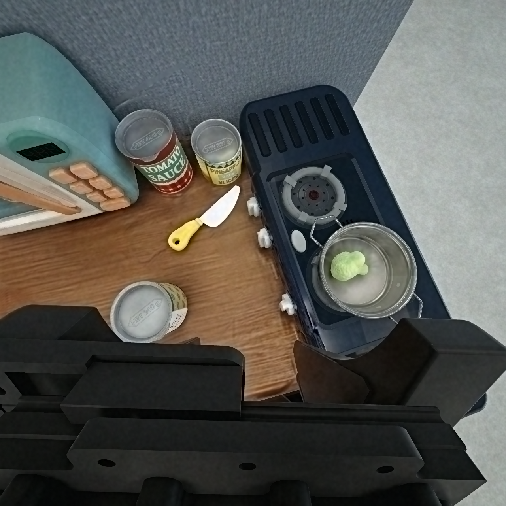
Lining the jaws up with the toy knife @ (210, 217) requires a translation of 5.8cm to the left and 5.2cm up.
The approach-axis offset between the TCP and the silver pot @ (394, 283) is 7.6cm.
For the can @ (176, 292) versus the tomato sauce can @ (170, 176), the item nearer the tool tip is the can.
Straight-line range from the fingertips to the spot at (43, 148): 23.5cm.
Measured against the claw, the silver pot @ (394, 283) lies right.
To be level with the toy knife @ (210, 217), the gripper must still advance 17.3cm.
Judging by the wrist camera, the tool tip reaches alignment with the spot at (319, 60) by moving up.
